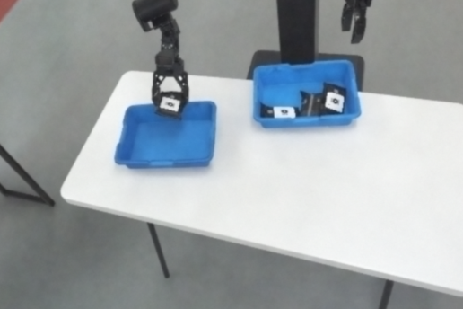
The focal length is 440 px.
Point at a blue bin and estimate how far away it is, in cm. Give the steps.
Position in the image: (188, 135)
Opposite edges: (120, 136), (215, 133)
Apparent size = sqrt((215 - 120)**2 + (136 - 133)**2) = 95 px
Physical size ~ 31.7 cm
Depth = focal length * physical size / apparent size = 440 * 31.7 / 95 = 146.8 cm
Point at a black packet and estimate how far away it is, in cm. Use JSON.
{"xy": [170, 109], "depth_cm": 135.1}
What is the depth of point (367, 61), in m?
2.524
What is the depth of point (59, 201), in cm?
236.7
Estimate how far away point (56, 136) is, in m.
2.675
